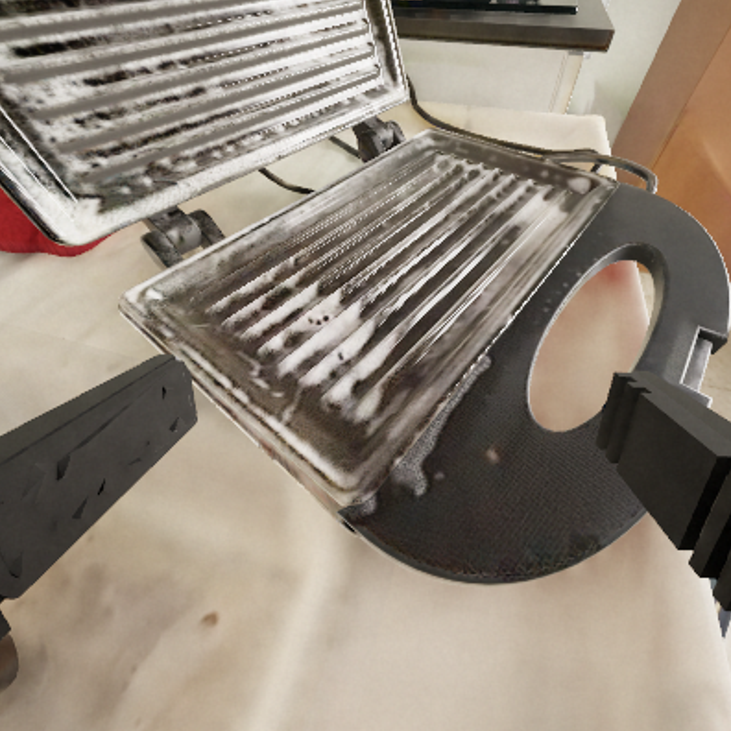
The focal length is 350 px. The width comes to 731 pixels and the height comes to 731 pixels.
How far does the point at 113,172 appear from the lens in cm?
15.1

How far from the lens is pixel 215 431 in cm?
16.5

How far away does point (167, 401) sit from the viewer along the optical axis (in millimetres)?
69

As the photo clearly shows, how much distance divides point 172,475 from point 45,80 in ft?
0.580

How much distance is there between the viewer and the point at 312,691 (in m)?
0.107

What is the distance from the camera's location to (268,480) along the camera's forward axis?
17.3cm

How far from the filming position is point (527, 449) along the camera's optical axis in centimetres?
9.7

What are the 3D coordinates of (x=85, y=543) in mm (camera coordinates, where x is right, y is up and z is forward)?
(-165, -105, 233)

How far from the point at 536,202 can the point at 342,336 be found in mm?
136

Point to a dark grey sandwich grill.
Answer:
[447,288]

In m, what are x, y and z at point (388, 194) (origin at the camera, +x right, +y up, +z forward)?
(0.014, 0.097, 0.190)

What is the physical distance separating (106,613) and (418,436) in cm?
21.9

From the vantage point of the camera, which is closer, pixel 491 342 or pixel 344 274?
pixel 491 342

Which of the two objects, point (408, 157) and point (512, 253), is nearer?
point (512, 253)

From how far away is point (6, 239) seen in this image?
23.6 centimetres

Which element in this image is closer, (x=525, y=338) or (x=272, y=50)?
(x=525, y=338)

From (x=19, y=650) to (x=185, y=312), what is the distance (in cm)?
20.4

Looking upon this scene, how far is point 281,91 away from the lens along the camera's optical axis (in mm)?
184
